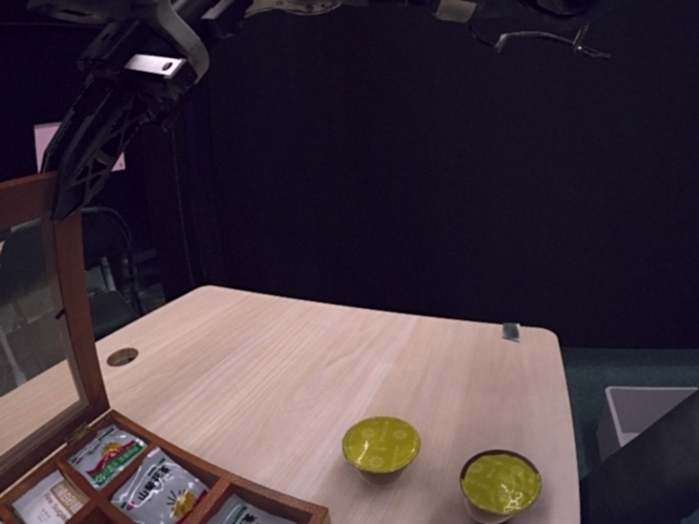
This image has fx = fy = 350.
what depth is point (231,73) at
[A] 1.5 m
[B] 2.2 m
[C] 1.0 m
A

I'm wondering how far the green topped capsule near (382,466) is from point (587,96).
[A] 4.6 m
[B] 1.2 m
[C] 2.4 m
B

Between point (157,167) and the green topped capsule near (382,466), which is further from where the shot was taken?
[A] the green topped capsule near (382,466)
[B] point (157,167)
B

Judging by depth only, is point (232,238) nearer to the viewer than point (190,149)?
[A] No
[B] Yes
A

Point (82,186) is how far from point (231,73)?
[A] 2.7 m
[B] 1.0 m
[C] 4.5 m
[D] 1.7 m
D

